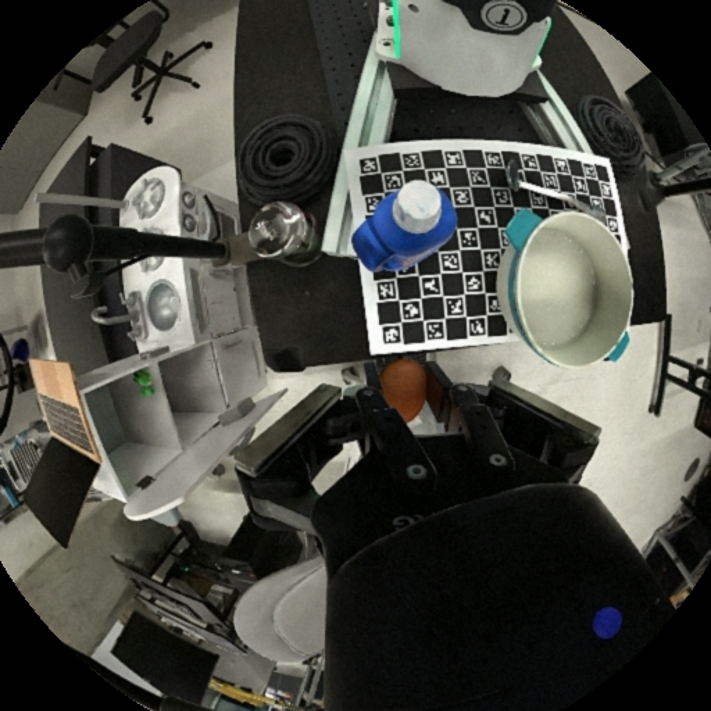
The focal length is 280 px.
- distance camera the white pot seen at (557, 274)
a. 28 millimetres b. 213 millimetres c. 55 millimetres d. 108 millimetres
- b. 213 millimetres
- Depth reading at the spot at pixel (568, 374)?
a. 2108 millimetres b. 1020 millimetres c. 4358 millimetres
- b. 1020 millimetres
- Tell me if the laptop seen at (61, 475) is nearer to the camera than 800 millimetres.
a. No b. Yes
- b. Yes
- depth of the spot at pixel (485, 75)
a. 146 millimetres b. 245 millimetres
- a. 146 millimetres
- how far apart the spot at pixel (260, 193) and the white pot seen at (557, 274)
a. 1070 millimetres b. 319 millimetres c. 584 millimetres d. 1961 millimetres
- b. 319 millimetres
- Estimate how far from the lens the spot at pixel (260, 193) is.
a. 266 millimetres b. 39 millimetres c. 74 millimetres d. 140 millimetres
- a. 266 millimetres
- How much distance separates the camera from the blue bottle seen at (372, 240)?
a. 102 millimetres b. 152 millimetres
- b. 152 millimetres
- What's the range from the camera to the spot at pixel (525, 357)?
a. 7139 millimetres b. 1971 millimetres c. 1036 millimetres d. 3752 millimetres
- c. 1036 millimetres
